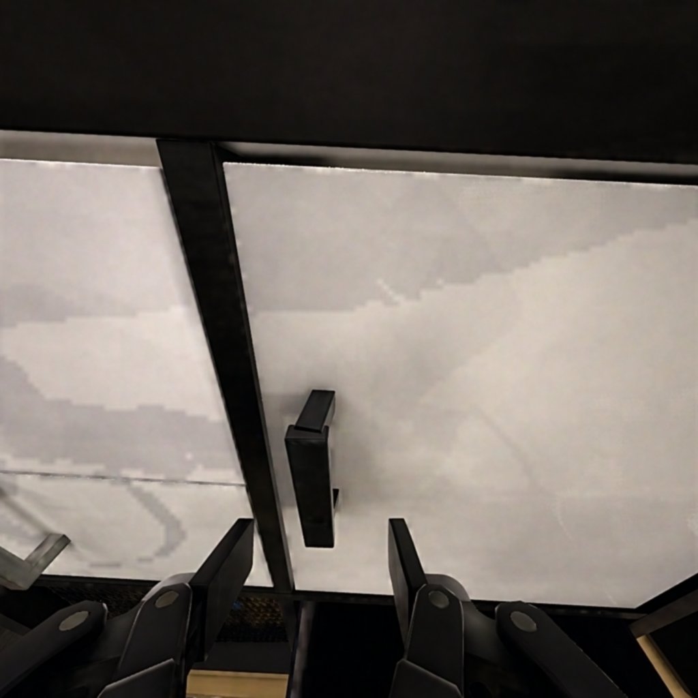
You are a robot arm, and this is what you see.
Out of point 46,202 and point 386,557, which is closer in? point 46,202
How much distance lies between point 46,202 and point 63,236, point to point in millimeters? ~10mm
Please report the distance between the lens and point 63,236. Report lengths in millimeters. ~86mm
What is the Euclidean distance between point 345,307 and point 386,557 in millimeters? ~214mm
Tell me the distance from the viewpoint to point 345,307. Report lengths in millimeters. ~95mm
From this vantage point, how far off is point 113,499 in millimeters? ~169mm
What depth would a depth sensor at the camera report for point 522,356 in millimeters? ~103mm
